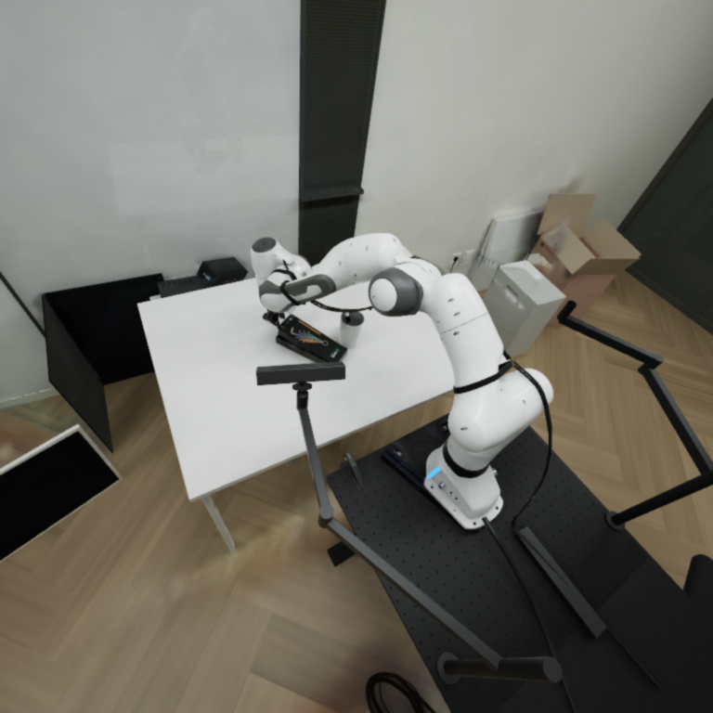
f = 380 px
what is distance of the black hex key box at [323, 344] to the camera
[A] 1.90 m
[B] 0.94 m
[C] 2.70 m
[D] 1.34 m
D
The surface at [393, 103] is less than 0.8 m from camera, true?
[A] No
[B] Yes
A
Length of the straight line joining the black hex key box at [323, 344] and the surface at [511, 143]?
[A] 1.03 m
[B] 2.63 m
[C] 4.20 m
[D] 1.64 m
D
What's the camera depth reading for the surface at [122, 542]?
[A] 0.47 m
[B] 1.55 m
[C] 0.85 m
B
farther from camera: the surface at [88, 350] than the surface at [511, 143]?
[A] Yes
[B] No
B
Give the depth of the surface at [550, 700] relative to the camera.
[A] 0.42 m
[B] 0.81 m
B
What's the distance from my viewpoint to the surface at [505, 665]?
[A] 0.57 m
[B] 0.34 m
A
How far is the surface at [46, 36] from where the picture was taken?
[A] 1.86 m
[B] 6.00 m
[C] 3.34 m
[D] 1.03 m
D
